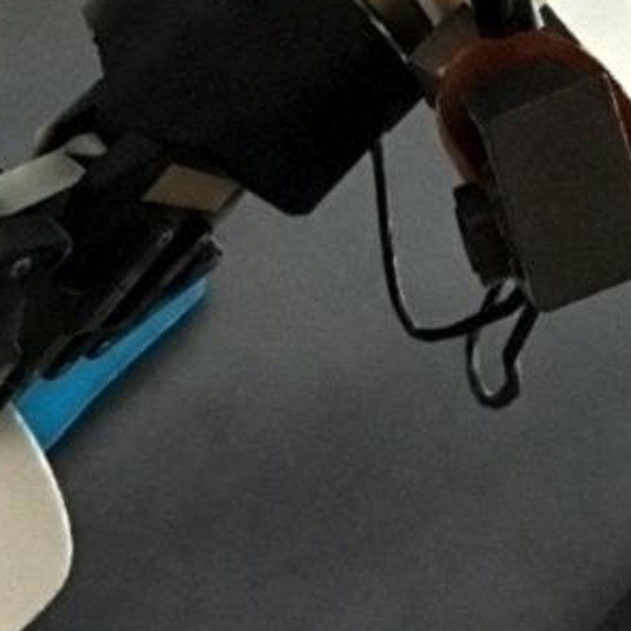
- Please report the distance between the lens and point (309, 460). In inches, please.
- It's roughly 13.1 in from the lens.
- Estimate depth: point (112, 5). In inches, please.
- I'd say 7.1 in.
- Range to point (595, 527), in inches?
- I'd say 14.5 in.
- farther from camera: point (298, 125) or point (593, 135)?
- Point (298, 125) is the farther one.
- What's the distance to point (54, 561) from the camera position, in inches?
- I'd say 9.0 in.
